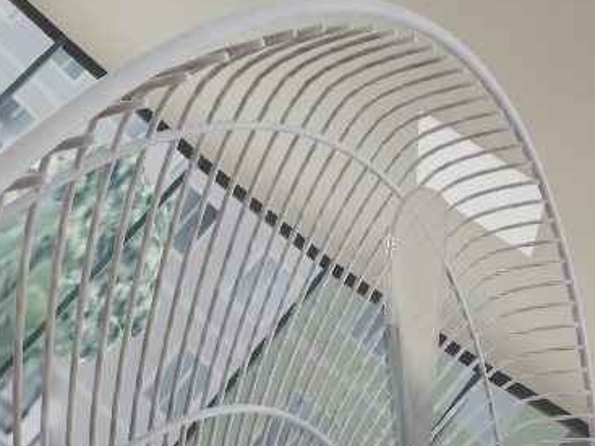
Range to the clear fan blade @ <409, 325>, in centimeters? 18.0 centimeters
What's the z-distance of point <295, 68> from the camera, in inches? 8.8 inches
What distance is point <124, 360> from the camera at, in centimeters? 21.7 centimeters
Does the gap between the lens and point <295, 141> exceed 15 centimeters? Yep
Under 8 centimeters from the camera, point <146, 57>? Nope
